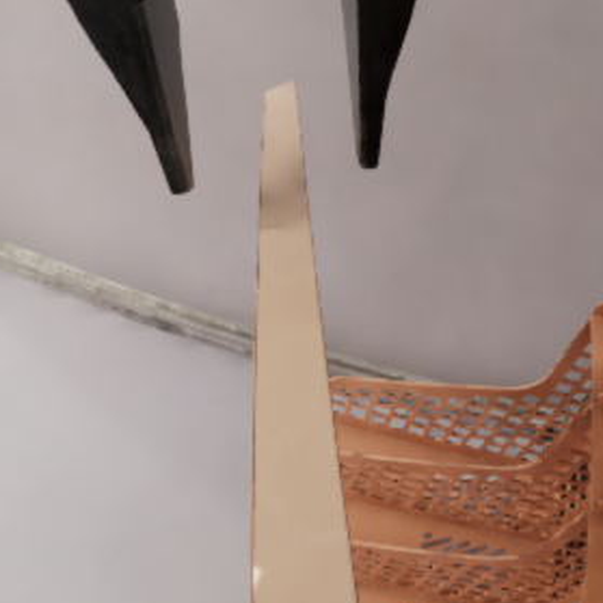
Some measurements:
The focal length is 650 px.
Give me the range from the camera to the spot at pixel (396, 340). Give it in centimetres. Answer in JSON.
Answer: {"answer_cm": 80.1}
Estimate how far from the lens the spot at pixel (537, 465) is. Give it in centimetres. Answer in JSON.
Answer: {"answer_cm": 49.5}
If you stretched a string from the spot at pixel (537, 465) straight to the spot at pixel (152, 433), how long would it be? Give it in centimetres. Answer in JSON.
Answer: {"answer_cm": 43.9}
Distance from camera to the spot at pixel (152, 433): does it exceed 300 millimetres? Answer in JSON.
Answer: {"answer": true}
